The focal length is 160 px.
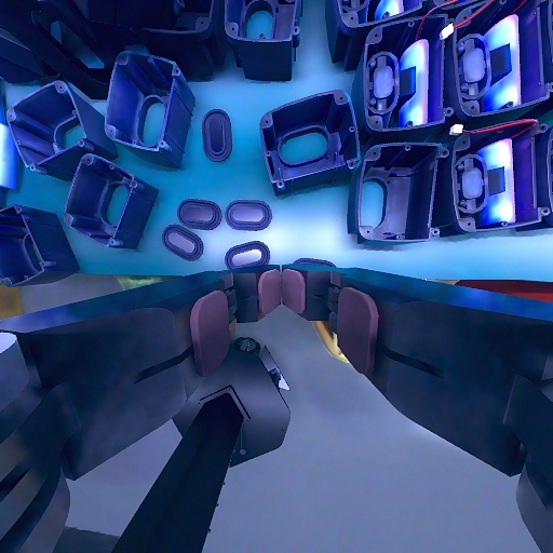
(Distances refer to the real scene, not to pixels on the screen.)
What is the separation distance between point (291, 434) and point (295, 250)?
1292mm

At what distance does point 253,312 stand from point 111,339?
0.237 feet

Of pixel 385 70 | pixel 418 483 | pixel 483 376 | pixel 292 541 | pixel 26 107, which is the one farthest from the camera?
pixel 292 541

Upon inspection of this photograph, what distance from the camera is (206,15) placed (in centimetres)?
15.8

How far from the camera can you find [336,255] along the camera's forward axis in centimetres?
16.9

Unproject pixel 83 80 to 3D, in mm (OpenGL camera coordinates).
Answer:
(-189, 192, -159)

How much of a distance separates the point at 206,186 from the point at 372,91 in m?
0.17

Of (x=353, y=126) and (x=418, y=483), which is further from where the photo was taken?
(x=418, y=483)

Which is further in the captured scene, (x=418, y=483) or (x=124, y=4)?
(x=418, y=483)

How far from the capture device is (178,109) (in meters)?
0.15

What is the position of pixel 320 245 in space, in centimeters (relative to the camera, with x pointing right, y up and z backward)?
(4.6, 3.2, -17.0)

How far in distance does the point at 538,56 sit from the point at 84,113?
37.5 centimetres

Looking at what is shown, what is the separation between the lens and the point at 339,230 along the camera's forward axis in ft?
0.55

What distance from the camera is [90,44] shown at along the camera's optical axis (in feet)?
0.44

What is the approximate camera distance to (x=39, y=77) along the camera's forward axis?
0.18 meters

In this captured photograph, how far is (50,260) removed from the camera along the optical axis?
0.18 metres

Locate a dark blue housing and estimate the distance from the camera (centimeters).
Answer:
(92, 172), 16.5 centimeters

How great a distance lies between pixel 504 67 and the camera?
121 millimetres
